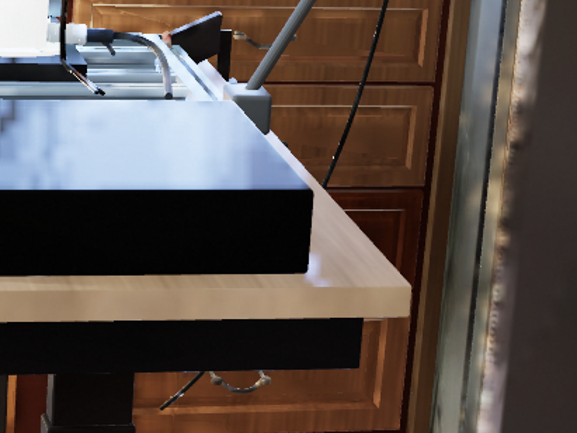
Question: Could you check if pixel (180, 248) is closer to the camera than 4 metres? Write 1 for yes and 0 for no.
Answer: 1

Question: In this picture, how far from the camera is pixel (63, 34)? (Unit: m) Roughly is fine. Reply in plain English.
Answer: 3.2 metres from the camera.

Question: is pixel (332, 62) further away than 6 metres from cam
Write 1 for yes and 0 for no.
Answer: 0

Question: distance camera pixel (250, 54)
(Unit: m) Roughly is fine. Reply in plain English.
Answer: That's 3.8 metres.

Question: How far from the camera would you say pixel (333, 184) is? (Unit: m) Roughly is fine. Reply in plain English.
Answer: Depth: 3.9 metres.

